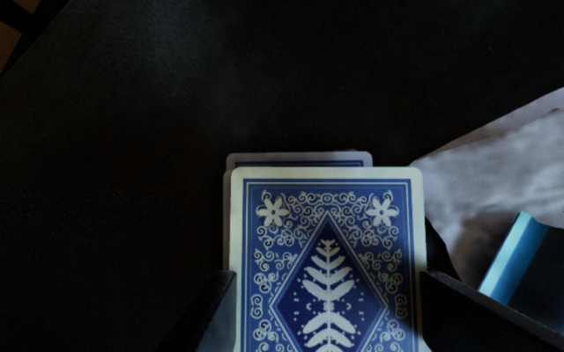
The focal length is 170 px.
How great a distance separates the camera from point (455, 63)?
90 millimetres

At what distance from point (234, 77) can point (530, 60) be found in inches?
6.04

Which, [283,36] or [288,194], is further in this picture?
[283,36]

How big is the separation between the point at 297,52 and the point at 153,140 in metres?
0.088

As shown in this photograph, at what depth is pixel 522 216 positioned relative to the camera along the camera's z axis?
0.073 metres

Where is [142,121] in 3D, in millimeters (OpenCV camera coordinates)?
(-73, -28, 90)

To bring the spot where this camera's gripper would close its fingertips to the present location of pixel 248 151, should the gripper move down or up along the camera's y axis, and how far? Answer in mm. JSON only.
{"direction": "up", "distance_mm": 53}

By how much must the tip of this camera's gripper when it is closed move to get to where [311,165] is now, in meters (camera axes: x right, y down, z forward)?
(-0.002, -0.045, 0.014)

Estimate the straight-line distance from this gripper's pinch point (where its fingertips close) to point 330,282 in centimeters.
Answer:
0.9

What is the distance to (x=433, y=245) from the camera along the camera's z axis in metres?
0.083

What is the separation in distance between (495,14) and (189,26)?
163 millimetres

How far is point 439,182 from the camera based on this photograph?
0.082 meters

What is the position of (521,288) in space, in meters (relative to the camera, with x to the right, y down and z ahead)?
(0.097, 0.046, 0.070)

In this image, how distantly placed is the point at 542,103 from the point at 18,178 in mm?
269

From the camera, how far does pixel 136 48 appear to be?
93 millimetres

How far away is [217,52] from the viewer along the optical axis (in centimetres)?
9.2

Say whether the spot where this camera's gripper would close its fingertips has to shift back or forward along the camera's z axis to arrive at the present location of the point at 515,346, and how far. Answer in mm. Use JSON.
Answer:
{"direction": "back", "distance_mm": 28}

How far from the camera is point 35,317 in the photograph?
3.31 inches

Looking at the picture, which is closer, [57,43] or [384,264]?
[384,264]

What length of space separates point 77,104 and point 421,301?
0.574 feet

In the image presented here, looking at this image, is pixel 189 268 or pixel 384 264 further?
pixel 189 268

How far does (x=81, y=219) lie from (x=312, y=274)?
0.380 feet

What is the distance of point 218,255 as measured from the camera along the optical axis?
0.085 metres

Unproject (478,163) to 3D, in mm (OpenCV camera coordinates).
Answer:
(83, -5, 73)

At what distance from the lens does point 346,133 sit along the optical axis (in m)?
0.088
